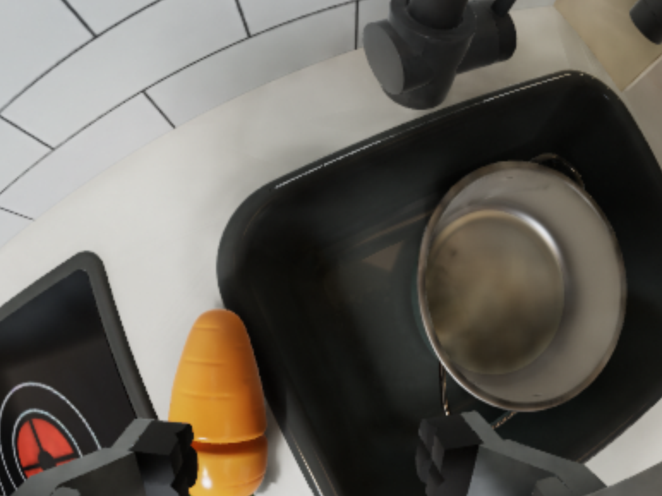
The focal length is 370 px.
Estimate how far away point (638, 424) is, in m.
0.12
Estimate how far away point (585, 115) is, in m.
0.16
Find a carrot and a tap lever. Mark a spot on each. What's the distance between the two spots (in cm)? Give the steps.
Carrot: at (227, 380), depth: about 11.6 cm
Tap lever: at (498, 7), depth: about 10.7 cm
Gap across the image: about 17.7 cm
Depth gap = 11.6 - 10.7 = 0.9 cm
Distance = sqrt(gap across the image^2 + depth gap^2) = sqrt(17.7^2 + 0.9^2) = 17.7 cm
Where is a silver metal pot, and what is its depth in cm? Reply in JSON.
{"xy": [513, 325], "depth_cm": 19.4}
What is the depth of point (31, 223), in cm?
16.8
